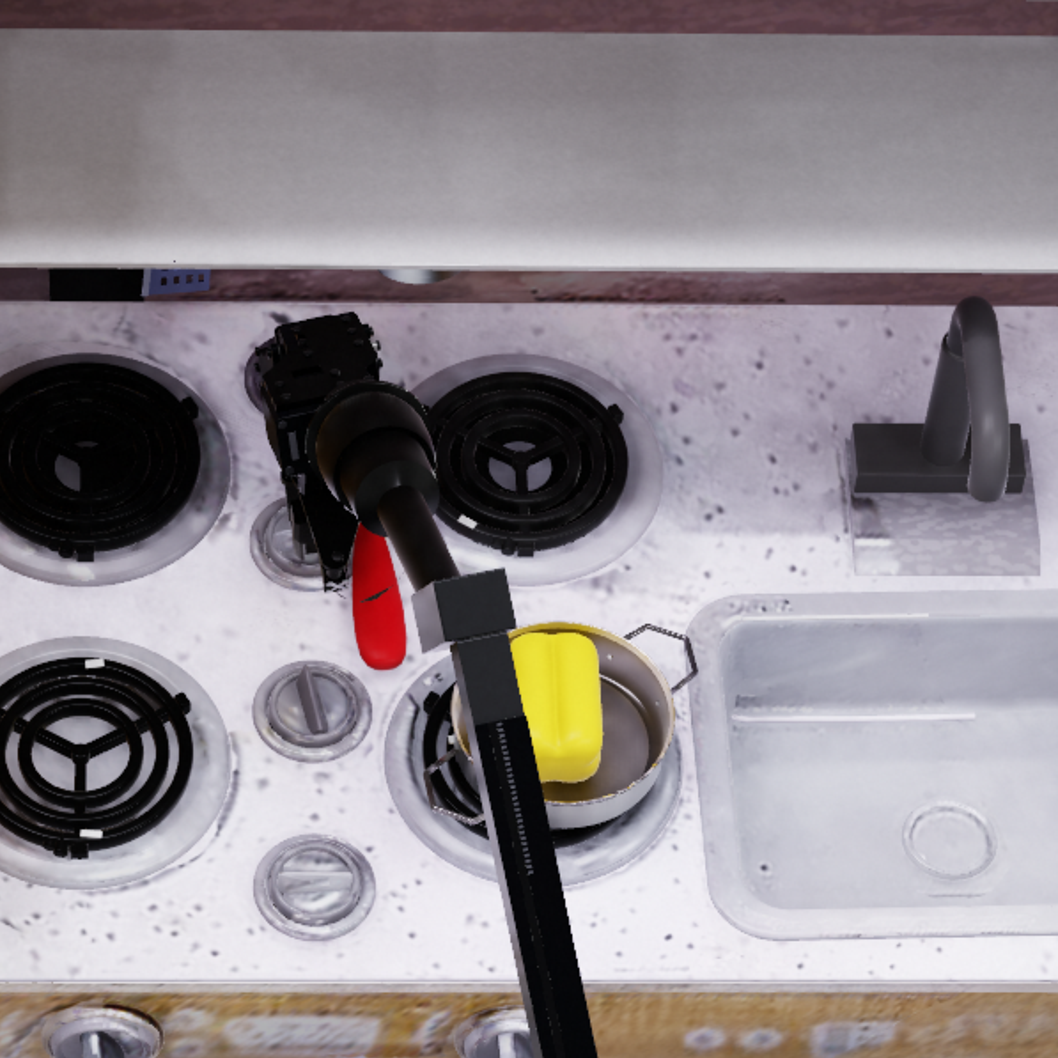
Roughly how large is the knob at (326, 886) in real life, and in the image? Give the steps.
Actual size ≈ 5.4 cm
Endpoints: (253, 886), (375, 886)
Size in pixels = 375 - 253 = 122 px
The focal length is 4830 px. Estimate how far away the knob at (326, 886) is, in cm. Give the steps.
Depth = focal length · actual size / size in pixels = 4830 · 5.4 / 122 = 213.8 cm
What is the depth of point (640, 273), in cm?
234.0
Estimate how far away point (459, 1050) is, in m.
2.184
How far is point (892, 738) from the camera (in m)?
2.298
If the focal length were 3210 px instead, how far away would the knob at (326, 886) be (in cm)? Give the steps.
Depth = focal length · actual size / size in pixels = 3210 · 5.4 / 122 = 142.1 cm
